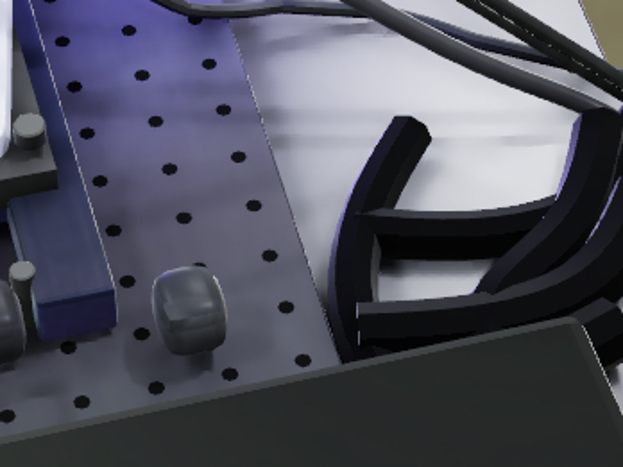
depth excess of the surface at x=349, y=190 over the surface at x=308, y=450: 19.3 cm
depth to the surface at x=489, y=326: 100.4 cm
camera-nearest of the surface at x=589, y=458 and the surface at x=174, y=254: The surface at x=589, y=458
